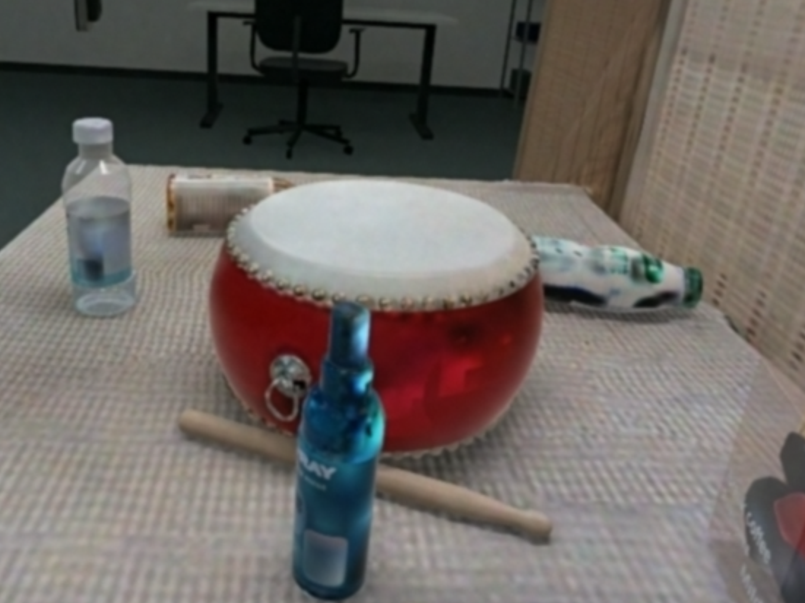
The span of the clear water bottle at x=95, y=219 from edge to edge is 5 centimeters.
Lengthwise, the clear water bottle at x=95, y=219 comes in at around 15 centimeters.
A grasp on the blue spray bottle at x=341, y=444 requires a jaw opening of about 4 centimeters.
